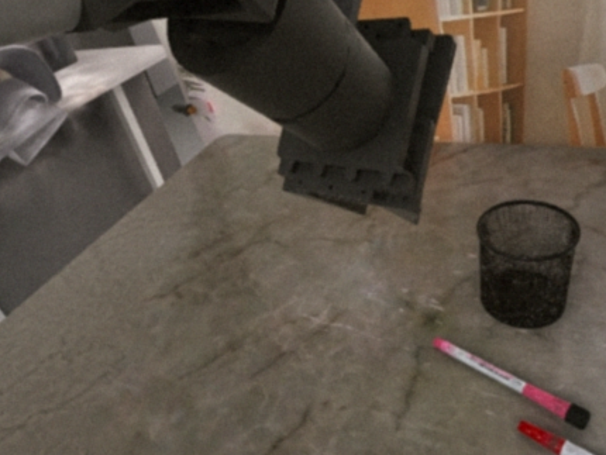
Looking at this photo, is the point at (314,6) or the black mesh pen cup at (550,310) farther from where the picture was taken?
the black mesh pen cup at (550,310)
Is the distance from the camera to the point at (523,427) smaller than the distance from the camera to the point at (502,199)? True or false?
true
Under 2000 mm from the camera, the point at (398,221)? True or false?
true
Give me the depth of the point at (595,86).
approx. 632 mm
From the viewpoint of this shot, is the point at (267,299) under 900 mm away? True or false?
true
depth from camera for the point at (250,431)
approx. 455 mm
